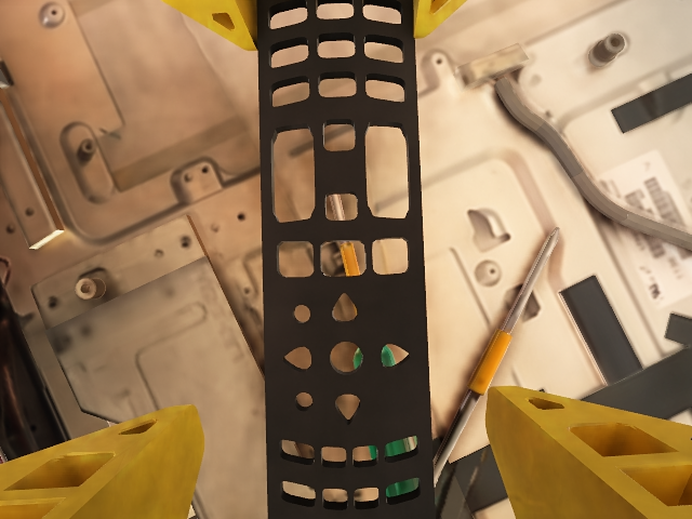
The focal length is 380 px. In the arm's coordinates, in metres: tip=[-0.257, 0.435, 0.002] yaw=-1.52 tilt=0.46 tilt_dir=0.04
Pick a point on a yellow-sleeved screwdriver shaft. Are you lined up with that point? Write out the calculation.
Yellow-sleeved screwdriver shaft: at (468, 404)
Going straight down, the gripper lands at: (341, 385)
Offset right in the image ≈ 0.066 m
Offset up in the image ≈ -0.041 m
Image right, in the arm's axes = (cos(yaw), sin(yaw)) = (cos(-1.52), sin(-1.52)) = (0.051, -0.999)
Image up, in the arm's axes = (-sin(yaw), cos(yaw)) = (0.999, 0.051)
Move = offset right · image right + offset up · image up = 0.066 · (0.051, -0.999) + (-0.041) · (0.999, 0.051) = (-0.038, -0.068) m
New position = tip + move = (-0.257, 0.435) + (-0.038, -0.068) = (-0.295, 0.367) m
Length of the move = √((-0.038)² + (-0.068)²) = 0.078 m
Lined up (within 0.02 m)? 0.078 ≥ 0.02, so no
